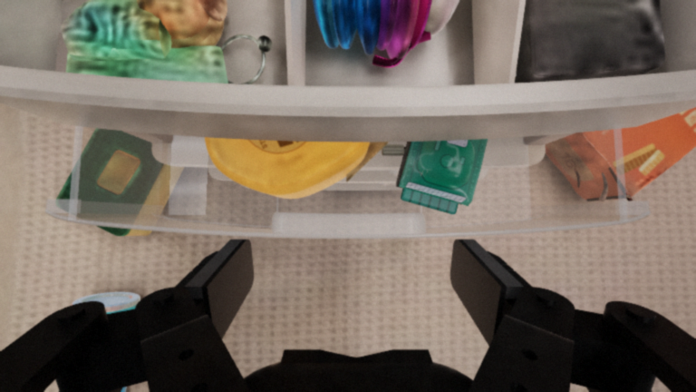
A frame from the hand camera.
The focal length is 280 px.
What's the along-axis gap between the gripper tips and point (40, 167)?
16.5 cm
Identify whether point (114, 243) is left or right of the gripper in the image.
left
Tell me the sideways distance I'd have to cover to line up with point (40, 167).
left by 31.0 cm
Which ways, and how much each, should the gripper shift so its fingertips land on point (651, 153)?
right by 24.8 cm, then up by 3.0 cm, then forward by 11.9 cm
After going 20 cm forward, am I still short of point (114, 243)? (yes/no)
no
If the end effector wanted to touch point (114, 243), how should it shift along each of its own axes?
left by 23.1 cm, then down by 6.0 cm, then forward by 14.0 cm
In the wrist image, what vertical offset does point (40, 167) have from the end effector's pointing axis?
up by 1.1 cm
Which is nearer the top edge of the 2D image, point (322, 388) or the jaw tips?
the jaw tips
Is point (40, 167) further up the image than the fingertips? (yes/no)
yes
